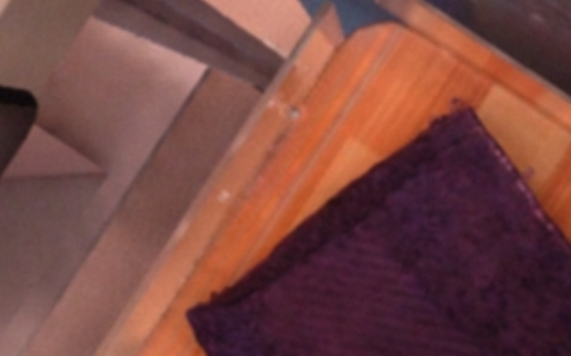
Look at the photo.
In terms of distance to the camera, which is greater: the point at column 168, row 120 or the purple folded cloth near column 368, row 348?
The point at column 168, row 120.
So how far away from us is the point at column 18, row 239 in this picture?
496 millimeters.
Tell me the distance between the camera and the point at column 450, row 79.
158 millimeters.
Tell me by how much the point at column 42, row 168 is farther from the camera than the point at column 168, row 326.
295 millimeters.
